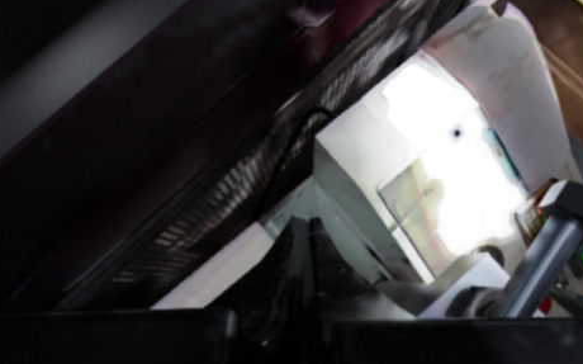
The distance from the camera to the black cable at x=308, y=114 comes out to 518 millimeters.
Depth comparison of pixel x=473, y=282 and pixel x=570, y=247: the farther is pixel x=473, y=282.
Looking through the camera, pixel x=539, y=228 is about 421 millimeters away.
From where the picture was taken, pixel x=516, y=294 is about 131 millimeters away.
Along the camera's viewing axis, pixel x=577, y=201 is 131 millimeters out.
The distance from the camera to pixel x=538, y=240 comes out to 136 millimeters.
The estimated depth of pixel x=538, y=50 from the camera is 379 millimeters.
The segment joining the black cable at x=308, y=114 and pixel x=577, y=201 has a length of 399 millimeters.
